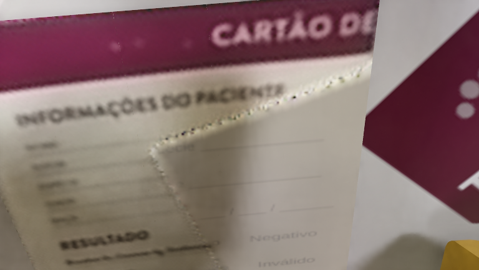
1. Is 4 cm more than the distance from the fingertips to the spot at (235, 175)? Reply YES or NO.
YES
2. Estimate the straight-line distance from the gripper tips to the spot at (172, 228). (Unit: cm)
approx 1.6 cm
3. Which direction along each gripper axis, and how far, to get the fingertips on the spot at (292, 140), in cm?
Go 1.5 cm to the right, 2.7 cm up and 0.9 cm forward.
